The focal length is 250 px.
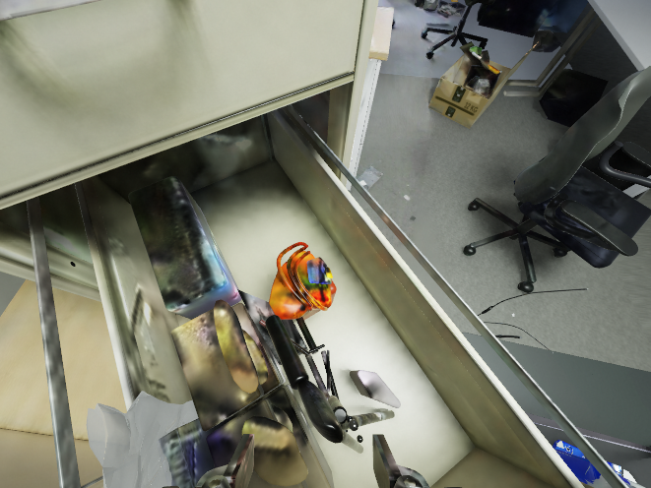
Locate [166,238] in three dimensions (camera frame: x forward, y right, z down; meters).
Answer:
(0.359, -0.239, -0.006)

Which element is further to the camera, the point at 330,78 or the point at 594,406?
the point at 594,406

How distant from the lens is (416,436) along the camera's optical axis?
353mm

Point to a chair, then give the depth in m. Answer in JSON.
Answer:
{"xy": [596, 223], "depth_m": 1.082}

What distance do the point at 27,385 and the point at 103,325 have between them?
167 millimetres

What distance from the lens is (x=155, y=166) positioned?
0.445 metres

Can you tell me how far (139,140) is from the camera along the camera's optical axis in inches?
7.34

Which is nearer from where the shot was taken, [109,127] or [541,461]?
[109,127]

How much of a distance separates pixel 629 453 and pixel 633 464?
21 mm

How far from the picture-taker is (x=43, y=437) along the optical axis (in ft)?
1.393

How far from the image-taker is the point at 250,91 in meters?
0.207

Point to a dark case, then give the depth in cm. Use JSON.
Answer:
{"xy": [155, 209], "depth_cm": 38.1}

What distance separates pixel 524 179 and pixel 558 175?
0.194m

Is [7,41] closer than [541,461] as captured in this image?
Yes

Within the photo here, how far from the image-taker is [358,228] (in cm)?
36.2

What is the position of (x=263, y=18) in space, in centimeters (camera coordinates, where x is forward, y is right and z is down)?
(17.4, -4.4, -15.3)

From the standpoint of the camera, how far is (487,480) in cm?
28.7

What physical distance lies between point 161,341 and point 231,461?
10.51 inches

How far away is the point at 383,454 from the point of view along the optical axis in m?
0.135
